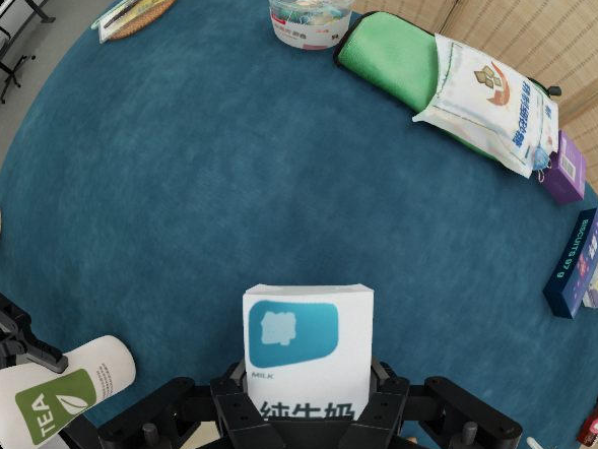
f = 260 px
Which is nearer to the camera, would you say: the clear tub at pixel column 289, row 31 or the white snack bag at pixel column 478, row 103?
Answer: The white snack bag.
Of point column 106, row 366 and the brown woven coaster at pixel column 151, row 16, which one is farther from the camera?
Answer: The brown woven coaster at pixel column 151, row 16.
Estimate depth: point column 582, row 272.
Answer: 18.3 centimeters.
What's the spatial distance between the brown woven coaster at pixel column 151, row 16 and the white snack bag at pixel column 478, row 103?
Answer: 49.6 centimeters.
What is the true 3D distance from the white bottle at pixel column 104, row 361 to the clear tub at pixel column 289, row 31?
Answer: 40.3 centimeters.
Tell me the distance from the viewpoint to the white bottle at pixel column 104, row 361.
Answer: 18.2 centimeters.
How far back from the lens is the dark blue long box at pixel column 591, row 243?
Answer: 18.6 centimeters.
